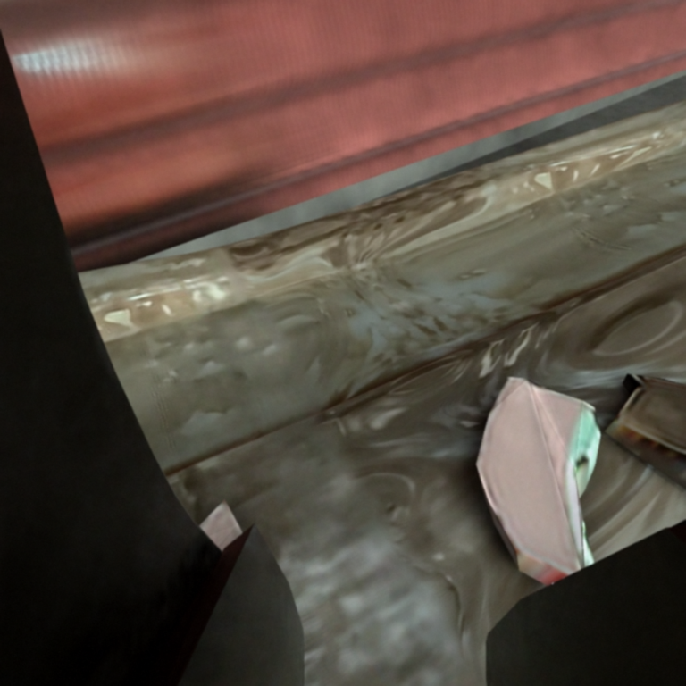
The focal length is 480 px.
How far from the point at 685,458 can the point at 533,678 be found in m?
0.146

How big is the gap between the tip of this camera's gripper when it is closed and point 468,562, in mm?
87

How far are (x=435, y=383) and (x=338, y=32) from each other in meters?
0.272

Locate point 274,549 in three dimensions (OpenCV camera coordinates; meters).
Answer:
(-0.022, 0.068, 0.157)

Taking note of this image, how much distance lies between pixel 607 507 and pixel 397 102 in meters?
0.368

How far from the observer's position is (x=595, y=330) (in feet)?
0.733

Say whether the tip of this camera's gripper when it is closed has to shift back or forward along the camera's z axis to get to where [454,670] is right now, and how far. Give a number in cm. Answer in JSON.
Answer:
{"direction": "forward", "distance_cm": 5.7}

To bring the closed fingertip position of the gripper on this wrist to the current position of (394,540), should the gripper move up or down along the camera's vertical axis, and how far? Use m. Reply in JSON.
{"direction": "down", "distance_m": 0.020}

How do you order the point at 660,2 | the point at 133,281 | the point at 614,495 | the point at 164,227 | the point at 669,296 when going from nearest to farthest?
the point at 614,495 < the point at 669,296 < the point at 133,281 < the point at 164,227 < the point at 660,2

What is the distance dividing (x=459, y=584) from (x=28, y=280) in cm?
16.4

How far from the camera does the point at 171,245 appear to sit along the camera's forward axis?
15.56 inches

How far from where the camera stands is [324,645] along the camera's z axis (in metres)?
0.141

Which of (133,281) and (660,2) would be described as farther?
(660,2)

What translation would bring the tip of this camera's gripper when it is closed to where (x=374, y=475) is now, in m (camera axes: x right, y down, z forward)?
(0.004, 0.002, 0.093)

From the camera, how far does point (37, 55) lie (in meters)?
0.257

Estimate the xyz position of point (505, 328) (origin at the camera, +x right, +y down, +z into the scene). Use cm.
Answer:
(8.4, -0.8, 24.8)

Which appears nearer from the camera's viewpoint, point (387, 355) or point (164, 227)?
point (387, 355)

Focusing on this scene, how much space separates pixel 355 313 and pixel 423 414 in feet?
0.313

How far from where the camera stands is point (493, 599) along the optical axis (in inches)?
5.91

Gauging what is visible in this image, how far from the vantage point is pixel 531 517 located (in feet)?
0.501

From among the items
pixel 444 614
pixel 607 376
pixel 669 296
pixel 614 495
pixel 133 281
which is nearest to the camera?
pixel 444 614

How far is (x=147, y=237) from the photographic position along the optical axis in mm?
381

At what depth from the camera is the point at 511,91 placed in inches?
18.75

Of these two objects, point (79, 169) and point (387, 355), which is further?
point (79, 169)

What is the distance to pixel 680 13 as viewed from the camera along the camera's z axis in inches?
22.08

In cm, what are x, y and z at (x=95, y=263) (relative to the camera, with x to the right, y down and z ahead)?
(-19.1, -6.2, 37.0)

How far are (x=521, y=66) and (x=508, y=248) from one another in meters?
0.276
